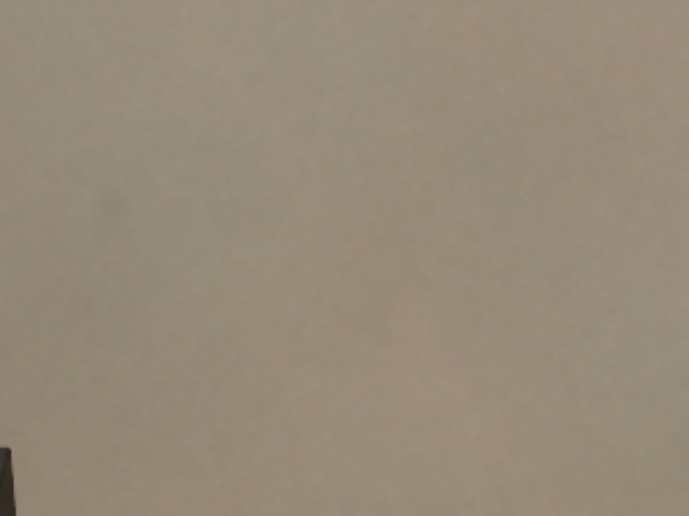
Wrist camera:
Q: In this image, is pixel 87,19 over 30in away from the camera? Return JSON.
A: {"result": false}
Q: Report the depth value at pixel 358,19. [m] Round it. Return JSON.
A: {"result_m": 0.35}
